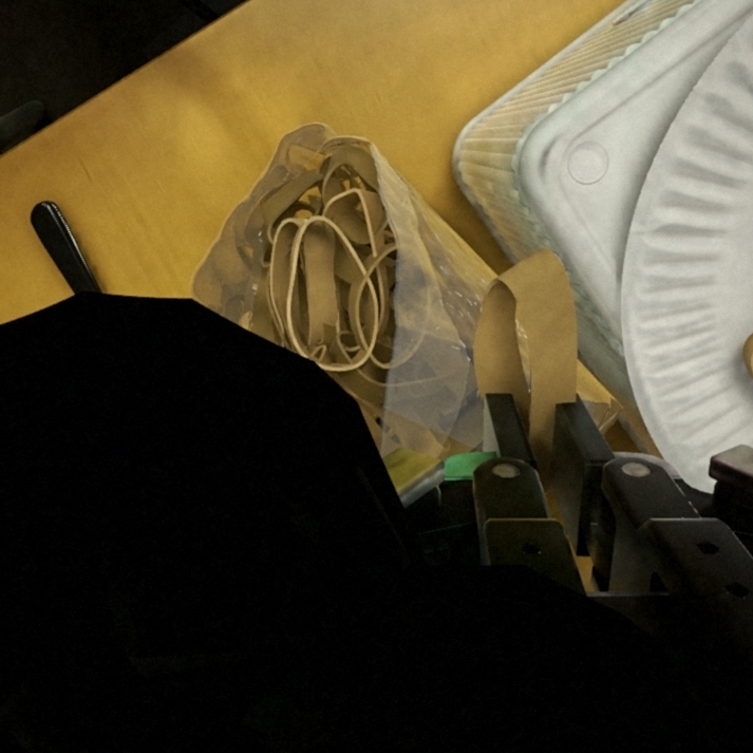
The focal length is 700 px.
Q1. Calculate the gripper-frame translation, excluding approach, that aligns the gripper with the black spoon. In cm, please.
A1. 22.8 centimetres to the left / 1.9 centimetres up

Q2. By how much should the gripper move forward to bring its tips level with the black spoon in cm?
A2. 22.1 centimetres

